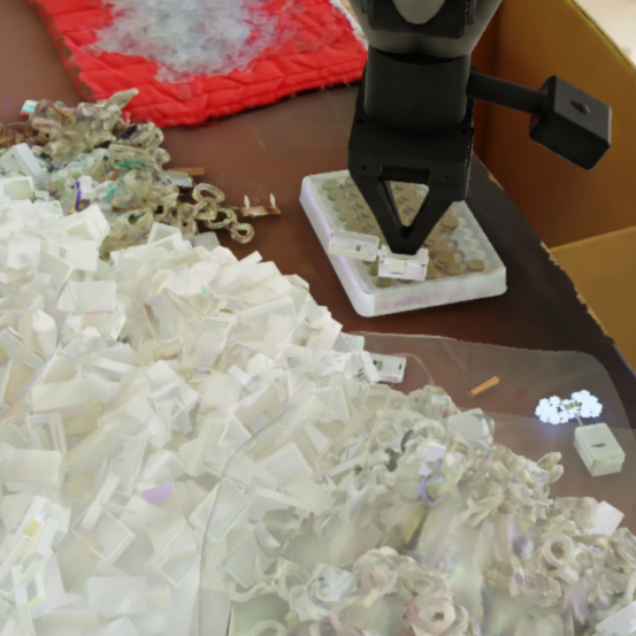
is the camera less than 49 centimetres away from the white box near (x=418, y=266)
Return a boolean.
false
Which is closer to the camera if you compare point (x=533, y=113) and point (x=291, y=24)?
point (x=533, y=113)
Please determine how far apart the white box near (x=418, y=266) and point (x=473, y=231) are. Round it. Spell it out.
nine centimetres
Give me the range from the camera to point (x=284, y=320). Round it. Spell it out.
one hundred four centimetres
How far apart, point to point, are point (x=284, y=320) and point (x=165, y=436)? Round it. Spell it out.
eleven centimetres
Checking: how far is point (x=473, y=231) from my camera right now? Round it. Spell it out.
one hundred twenty-one centimetres
